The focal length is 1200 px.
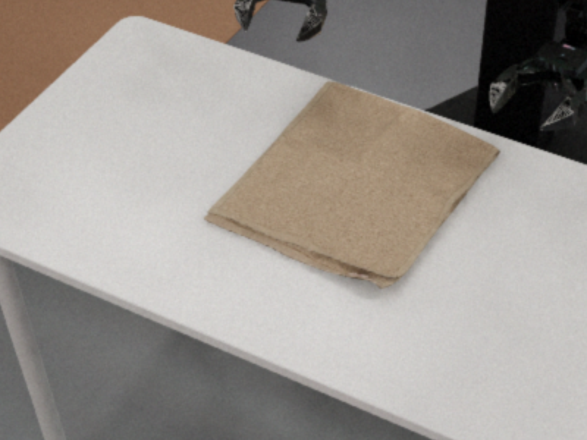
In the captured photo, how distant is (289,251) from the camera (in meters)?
1.85

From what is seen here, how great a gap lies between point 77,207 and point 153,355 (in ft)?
2.76

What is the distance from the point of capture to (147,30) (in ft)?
7.41

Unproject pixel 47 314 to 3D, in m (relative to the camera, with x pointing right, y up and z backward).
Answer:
(-0.568, -0.219, -2.803)

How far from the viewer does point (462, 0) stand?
3.59m

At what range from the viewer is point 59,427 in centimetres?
238.7

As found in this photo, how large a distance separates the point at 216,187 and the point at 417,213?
1.088ft

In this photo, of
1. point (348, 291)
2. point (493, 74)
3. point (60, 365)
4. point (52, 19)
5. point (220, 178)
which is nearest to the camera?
point (348, 291)

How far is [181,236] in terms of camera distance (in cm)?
188.3

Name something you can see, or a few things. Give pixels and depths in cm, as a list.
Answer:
- brown towel (323, 203): 190.4 cm

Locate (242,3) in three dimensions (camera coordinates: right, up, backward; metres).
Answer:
(-0.082, 0.355, -1.996)

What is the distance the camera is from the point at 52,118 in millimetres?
2090

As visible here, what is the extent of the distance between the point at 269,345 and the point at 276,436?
0.87 meters

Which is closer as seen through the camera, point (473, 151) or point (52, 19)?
point (473, 151)

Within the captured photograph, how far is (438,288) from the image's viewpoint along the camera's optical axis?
5.882 feet

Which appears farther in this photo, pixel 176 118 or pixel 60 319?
pixel 60 319

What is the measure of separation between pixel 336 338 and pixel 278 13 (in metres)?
2.00

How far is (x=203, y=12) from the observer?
3.58m
